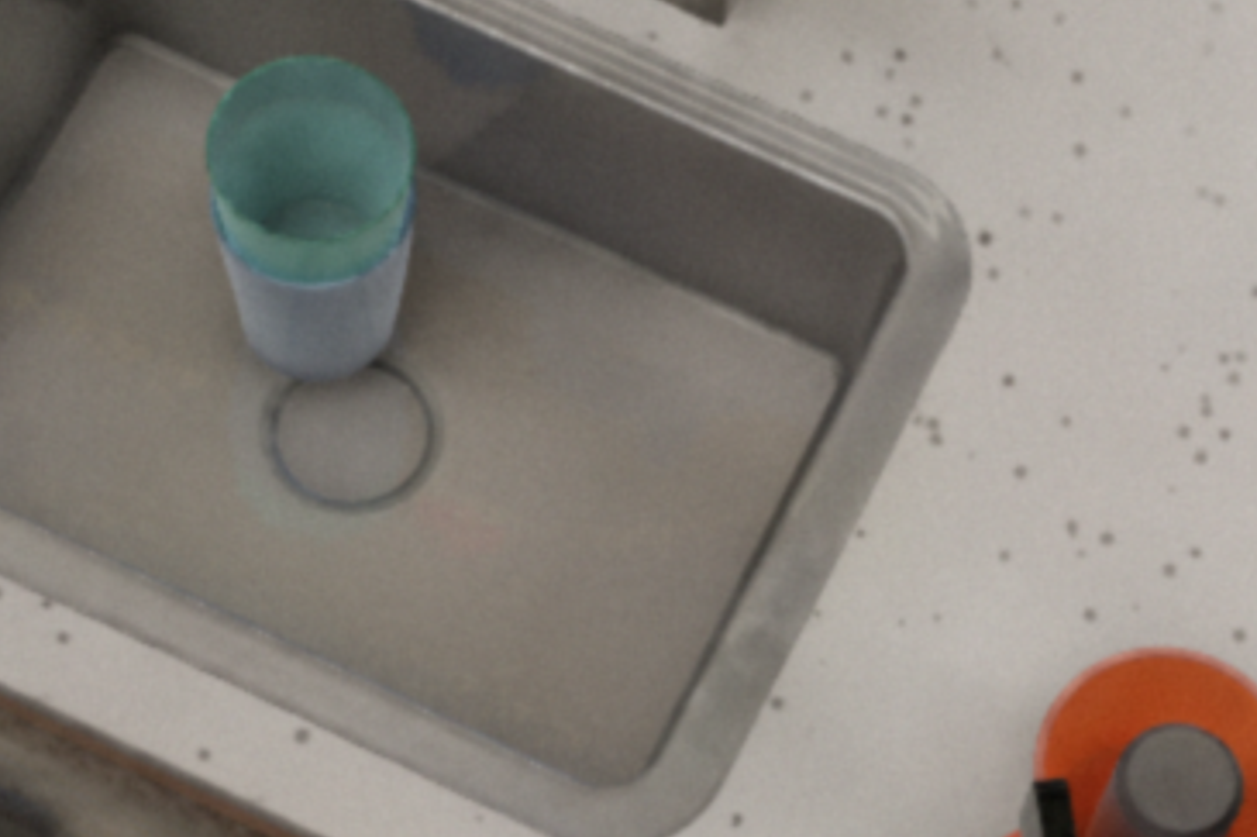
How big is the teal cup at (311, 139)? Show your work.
Real span ≈ 5.3 cm
Edge pixels: (311, 55), (311, 285)
Span in the image = 285 − 55 = 230 px
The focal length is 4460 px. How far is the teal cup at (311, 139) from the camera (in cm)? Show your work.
Distance = focal length × real span ÷ span in the image = 4460 × 5.3 ÷ 230 = 102.8 cm
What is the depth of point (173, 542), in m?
1.080
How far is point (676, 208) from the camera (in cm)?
108.5
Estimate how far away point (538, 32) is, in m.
1.058
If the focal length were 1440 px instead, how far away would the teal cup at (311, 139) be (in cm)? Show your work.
Distance = focal length × real span ÷ span in the image = 1440 × 5.3 ÷ 230 = 33.2 cm
